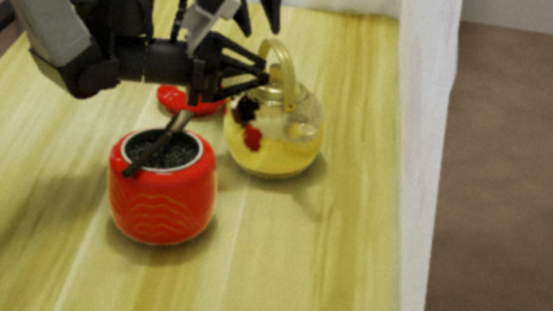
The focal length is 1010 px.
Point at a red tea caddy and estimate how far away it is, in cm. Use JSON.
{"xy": [148, 208], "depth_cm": 113.1}
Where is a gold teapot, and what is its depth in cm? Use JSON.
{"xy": [268, 148], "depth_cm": 125.3}
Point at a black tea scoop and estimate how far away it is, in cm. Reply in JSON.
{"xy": [186, 115], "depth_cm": 121.5}
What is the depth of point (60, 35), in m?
1.131
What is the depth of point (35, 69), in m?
1.531
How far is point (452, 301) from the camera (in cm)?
219.8
